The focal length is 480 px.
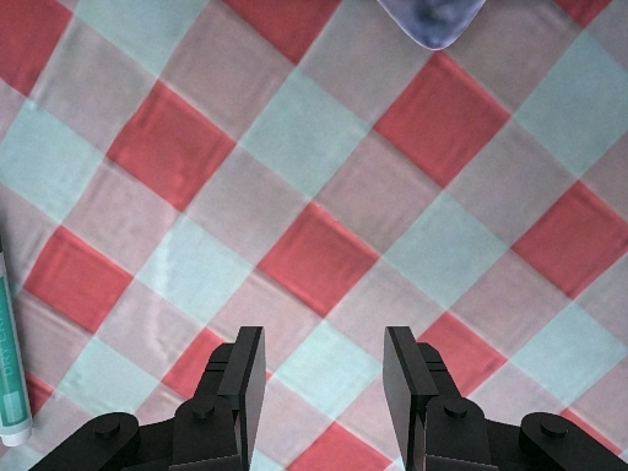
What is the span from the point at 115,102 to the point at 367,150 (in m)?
0.11

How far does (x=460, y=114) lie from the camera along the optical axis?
199 mm

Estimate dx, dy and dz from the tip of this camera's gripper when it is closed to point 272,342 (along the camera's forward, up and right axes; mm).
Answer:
(90, -14, -23)

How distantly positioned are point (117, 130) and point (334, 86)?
0.310ft

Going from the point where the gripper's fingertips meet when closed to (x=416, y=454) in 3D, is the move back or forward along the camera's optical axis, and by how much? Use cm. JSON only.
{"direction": "back", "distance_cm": 3.1}

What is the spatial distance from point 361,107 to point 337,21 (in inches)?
1.35

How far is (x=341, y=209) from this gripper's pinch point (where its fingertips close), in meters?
0.09

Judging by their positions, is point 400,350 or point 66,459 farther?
point 400,350

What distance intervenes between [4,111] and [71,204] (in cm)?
4.7

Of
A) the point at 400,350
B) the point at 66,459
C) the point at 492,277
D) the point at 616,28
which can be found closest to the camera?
the point at 66,459

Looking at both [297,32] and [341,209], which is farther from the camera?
[341,209]

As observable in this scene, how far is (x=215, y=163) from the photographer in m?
0.21

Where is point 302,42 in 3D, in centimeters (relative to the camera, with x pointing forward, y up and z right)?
(19.3, 7.7, -0.5)

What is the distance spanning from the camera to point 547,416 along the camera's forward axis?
10.2 cm

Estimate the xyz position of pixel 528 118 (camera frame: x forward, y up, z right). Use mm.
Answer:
(198, 48, 88)

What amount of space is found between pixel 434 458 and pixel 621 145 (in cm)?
17.5

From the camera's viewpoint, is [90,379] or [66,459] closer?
[66,459]

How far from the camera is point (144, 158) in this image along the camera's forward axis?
209 mm

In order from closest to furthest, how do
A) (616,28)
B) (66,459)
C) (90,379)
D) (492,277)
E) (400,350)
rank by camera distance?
(66,459)
(400,350)
(616,28)
(492,277)
(90,379)

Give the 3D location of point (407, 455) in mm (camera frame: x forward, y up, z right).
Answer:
(115, -53, 23)

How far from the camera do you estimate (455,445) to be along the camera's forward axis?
0.09 meters

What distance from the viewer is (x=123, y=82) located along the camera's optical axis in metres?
0.20

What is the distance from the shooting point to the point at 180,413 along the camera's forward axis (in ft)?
0.34

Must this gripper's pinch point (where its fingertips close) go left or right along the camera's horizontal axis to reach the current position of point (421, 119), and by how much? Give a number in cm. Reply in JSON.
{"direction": "right", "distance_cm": 4.1}

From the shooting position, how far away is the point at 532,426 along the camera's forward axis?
99 mm

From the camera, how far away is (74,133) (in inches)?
8.16

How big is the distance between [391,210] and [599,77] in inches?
3.82
